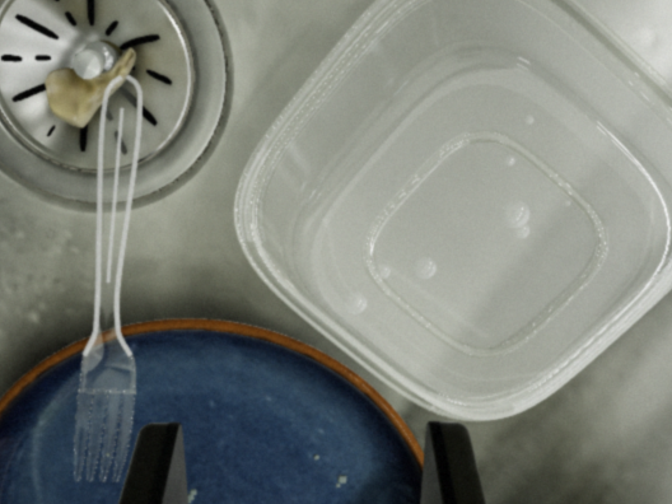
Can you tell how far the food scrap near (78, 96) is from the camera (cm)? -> Looks like 34.4 cm.
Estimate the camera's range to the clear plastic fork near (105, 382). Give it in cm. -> Close to 32.4 cm.
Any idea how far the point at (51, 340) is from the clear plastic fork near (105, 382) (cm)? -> roughly 5.3 cm
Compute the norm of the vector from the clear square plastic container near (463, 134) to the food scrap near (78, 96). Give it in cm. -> About 17.6 cm apart.
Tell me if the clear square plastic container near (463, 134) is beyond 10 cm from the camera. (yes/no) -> yes
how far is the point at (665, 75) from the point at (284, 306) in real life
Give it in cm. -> About 18.1 cm, straight-line.
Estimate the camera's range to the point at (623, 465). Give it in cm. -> I'd say 33.3 cm.
